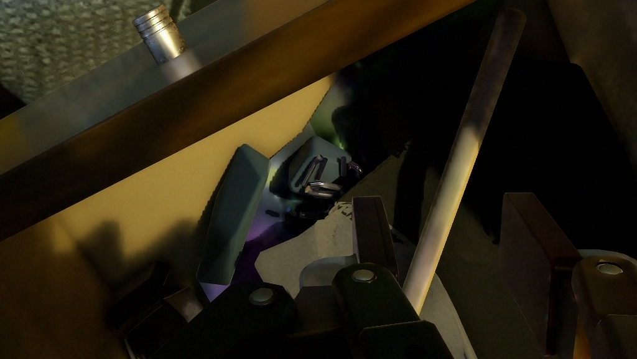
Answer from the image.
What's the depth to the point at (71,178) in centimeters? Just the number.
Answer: 18.1
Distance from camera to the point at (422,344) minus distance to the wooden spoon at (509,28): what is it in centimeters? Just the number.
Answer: -18.0
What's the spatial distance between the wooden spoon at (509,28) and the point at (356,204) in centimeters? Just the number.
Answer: 15.0
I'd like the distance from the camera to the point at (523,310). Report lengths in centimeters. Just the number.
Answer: 15.4
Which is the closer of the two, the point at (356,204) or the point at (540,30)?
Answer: point at (356,204)
